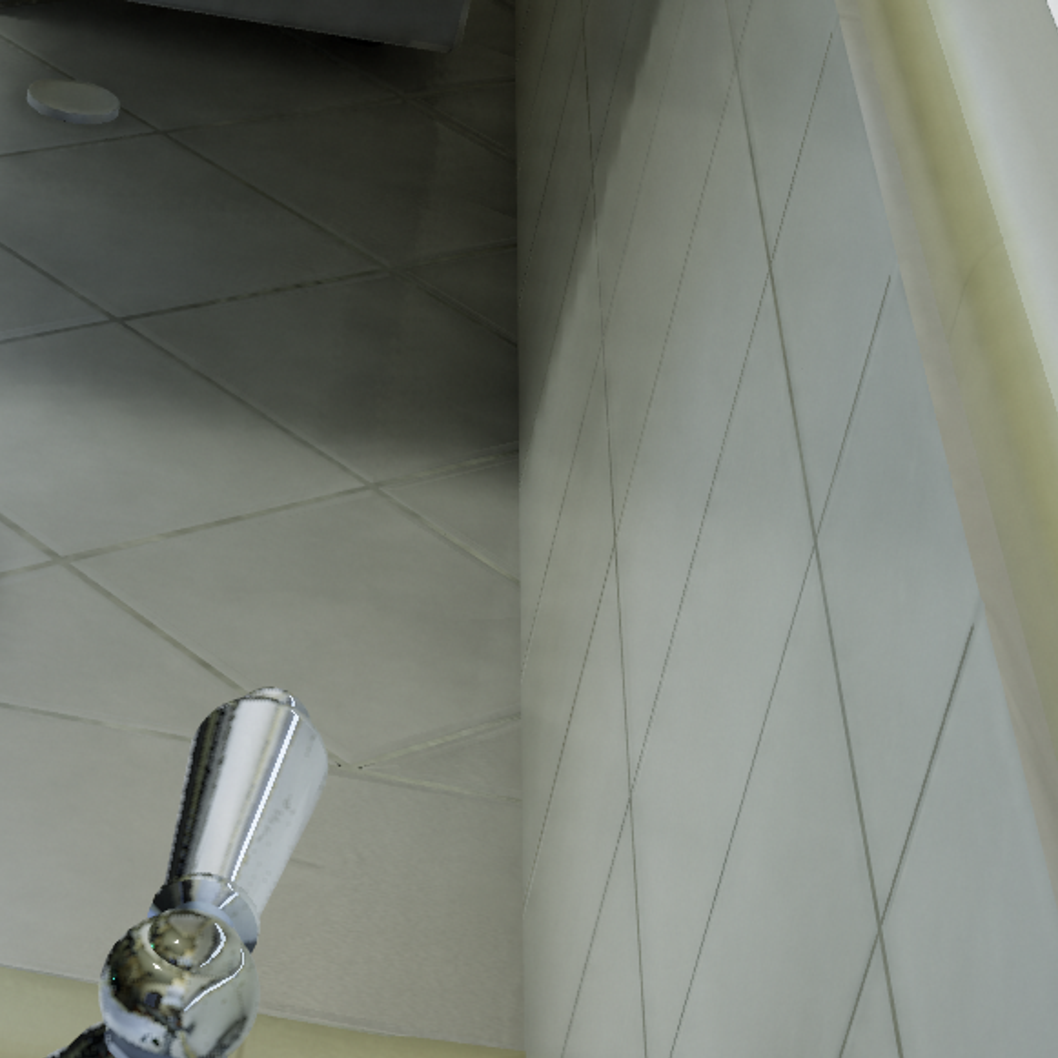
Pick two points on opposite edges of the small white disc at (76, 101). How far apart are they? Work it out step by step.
True size: about 3.0 cm
Edge pixels: (27, 93), (120, 109)
Size in the image = sqrt((120 - 27)^2 + (109 - 93)^2) = 94 px
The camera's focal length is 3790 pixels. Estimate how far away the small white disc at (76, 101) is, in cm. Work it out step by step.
Distance = focal length * true size / size in the image = 3790 * 3.0 / 94 = 121.0 cm
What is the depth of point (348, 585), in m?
0.979
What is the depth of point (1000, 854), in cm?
42.1
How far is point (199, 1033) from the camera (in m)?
0.465
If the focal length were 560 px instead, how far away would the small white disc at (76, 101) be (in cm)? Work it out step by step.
Distance = focal length * true size / size in the image = 560 * 3.0 / 94 = 17.9 cm
